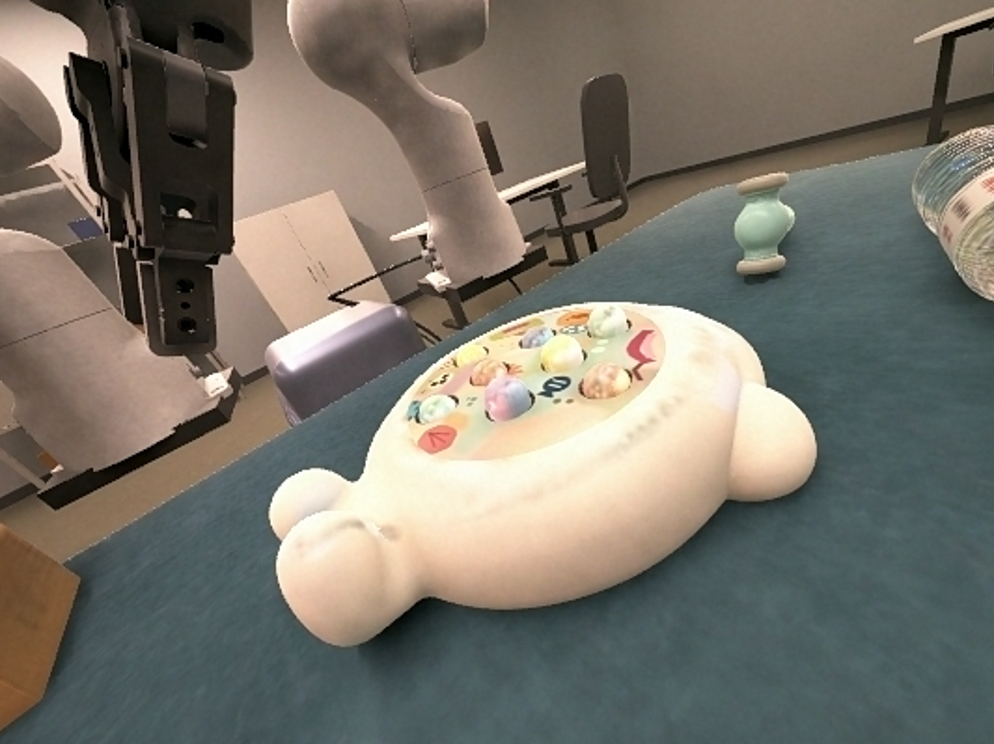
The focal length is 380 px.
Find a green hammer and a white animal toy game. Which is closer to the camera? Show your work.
Green hammer: at (771, 213), depth: about 29.2 cm
White animal toy game: at (513, 489), depth: about 13.5 cm
Depths: 13.5 < 29.2
Closer: white animal toy game
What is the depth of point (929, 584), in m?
0.113
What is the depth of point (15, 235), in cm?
36.2
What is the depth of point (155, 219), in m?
0.124
